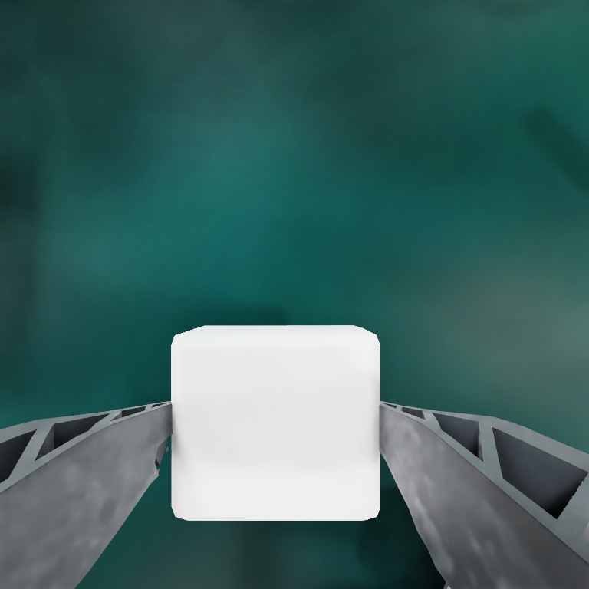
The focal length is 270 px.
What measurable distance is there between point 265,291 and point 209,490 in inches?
2.92

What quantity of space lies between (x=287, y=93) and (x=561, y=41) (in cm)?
12.6

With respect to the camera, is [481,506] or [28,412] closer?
[481,506]

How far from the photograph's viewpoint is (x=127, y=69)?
12.2 cm

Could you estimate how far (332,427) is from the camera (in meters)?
0.07

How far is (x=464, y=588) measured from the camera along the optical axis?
4.0cm

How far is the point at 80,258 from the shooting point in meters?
0.12

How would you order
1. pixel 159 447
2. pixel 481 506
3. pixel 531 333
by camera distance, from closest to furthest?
pixel 481 506, pixel 159 447, pixel 531 333

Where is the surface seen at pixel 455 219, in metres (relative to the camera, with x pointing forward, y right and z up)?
(0.121, 0.073, 0.034)

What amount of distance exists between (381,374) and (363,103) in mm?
123

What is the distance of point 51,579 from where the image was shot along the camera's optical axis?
0.128 feet

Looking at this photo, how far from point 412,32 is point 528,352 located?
0.505ft

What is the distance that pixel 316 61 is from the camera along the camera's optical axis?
122mm

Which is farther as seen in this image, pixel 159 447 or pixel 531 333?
pixel 531 333

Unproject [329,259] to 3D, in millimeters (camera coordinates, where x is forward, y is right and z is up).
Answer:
(121, 16, 16)

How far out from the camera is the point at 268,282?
122mm

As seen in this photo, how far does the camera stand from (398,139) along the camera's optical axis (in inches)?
4.77
